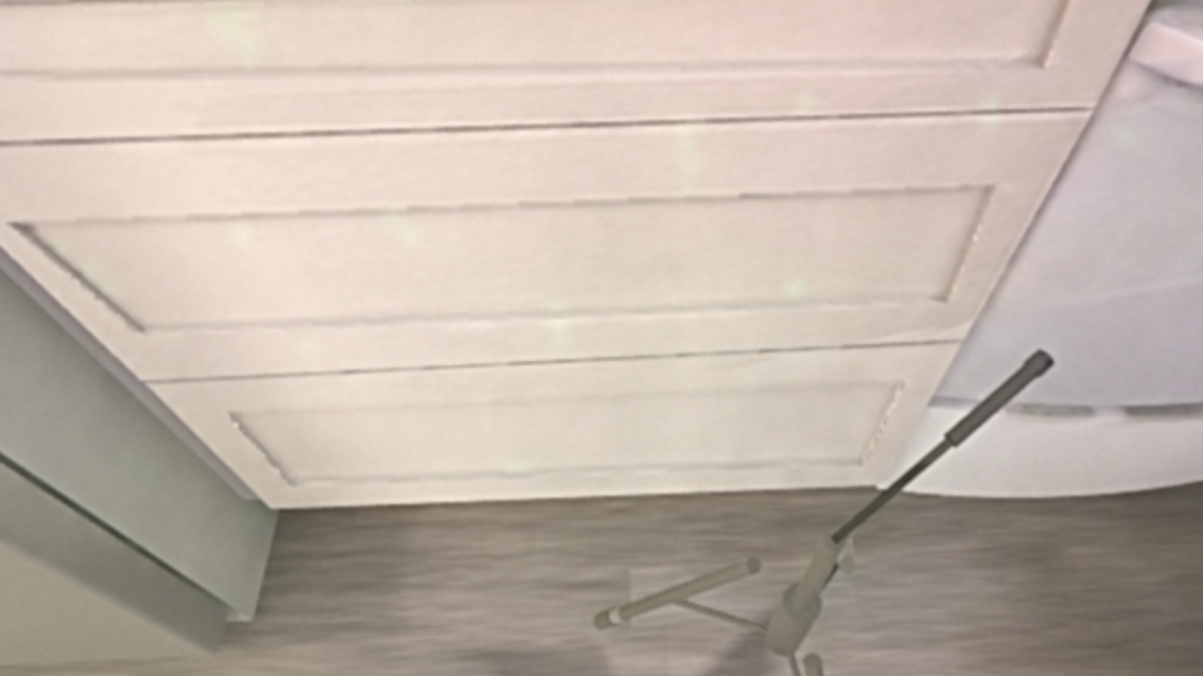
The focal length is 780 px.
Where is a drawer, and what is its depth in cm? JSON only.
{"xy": [276, 259], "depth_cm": 63.5}
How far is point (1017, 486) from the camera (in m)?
1.040
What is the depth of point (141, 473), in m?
0.813
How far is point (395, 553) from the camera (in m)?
1.086
